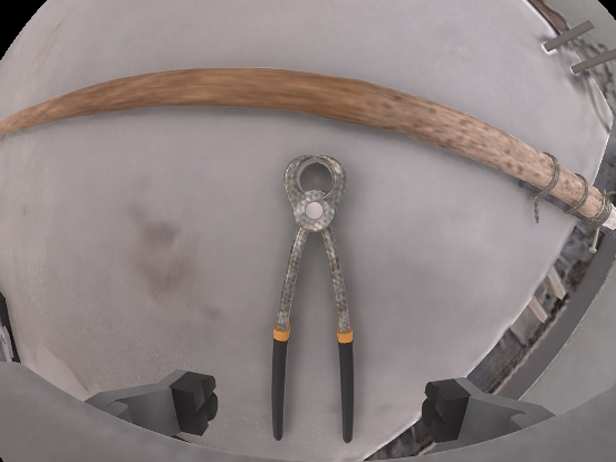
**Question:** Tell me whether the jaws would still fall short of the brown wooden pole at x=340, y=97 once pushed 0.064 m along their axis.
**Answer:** no

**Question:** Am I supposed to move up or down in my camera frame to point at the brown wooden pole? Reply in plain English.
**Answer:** In the camera picture, the jaws need to travel toward the brown wooden pole by going up.

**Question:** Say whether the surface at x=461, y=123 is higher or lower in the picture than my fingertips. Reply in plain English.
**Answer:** The surface at x=461, y=123 is higher in the picture.

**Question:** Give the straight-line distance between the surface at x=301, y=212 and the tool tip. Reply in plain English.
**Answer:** Right now, the surface at x=301, y=212 is 0.088 m from the gripper tips.

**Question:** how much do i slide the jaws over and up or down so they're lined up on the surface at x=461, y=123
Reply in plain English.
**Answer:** The in-plane displacement between the gripper axis and the surface at x=461, y=123 amounts to 0.074 m to the right and 0.123 m up.

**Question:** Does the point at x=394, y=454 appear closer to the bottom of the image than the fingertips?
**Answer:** Yes.

